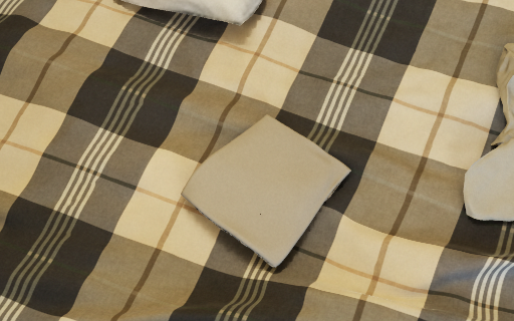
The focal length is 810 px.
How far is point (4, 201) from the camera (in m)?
1.215
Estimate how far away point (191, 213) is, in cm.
120.5
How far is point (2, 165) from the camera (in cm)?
124.7
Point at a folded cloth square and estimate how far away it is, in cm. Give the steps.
Pixel: (255, 203)
Edges: (219, 149), (312, 219)
Span in pixels = sqrt((312 - 219)**2 + (219 - 149)**2) = 116 px
Physical span ~ 17.5 cm
Depth = focal length * physical span / span in pixels = 810 * 17.5 / 116 = 122.2 cm
